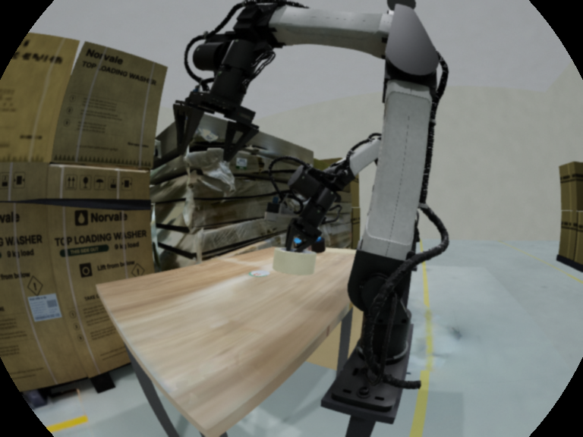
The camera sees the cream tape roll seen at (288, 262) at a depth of 477 millimetres.
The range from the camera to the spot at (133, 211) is 973 millimetres.
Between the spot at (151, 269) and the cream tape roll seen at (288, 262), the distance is 1003 millimetres.
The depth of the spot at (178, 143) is 295 millimetres.
